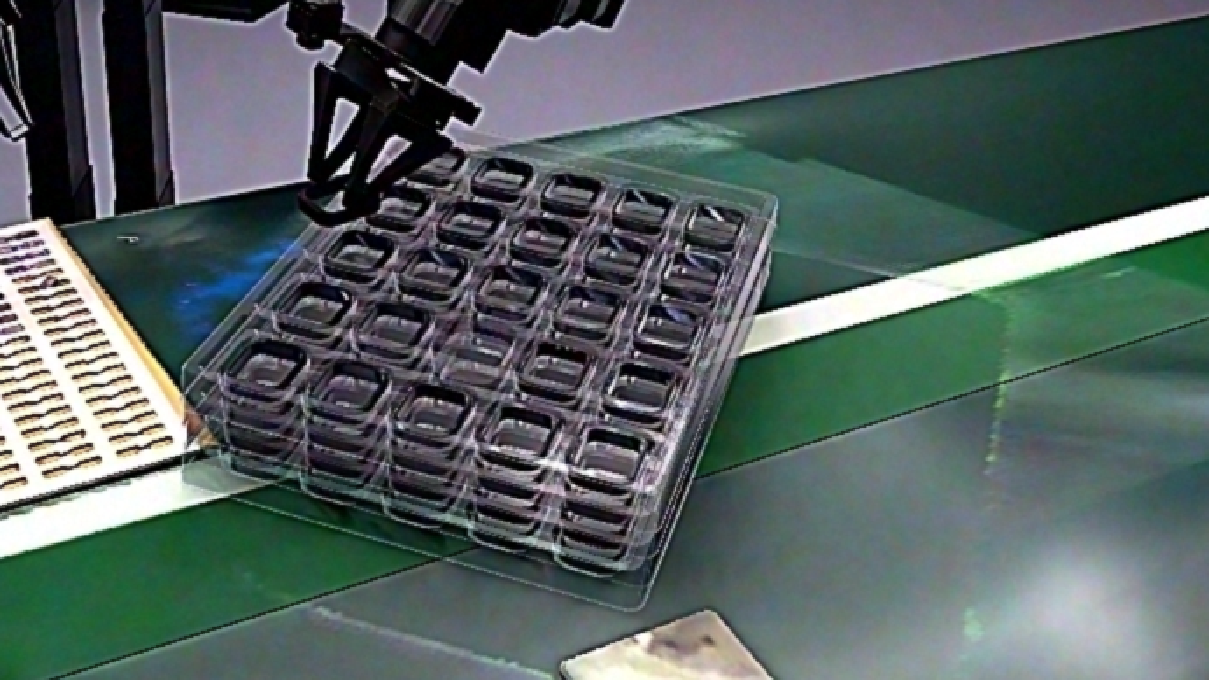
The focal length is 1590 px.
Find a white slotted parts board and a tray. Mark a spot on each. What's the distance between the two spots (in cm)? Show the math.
White slotted parts board: at (98, 381), depth ≈ 106.7 cm
Tray: at (542, 577), depth ≈ 94.5 cm
Offset in the image plane ≈ 31.5 cm
Depth offset = 106.7 − 94.5 = 12.2 cm
Total distance = √(offset in the image plane² + depth offset²) = √(31.5² + 12.2²) = 33.8 cm
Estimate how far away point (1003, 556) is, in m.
1.002
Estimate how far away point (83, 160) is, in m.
1.810
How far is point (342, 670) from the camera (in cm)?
88.2
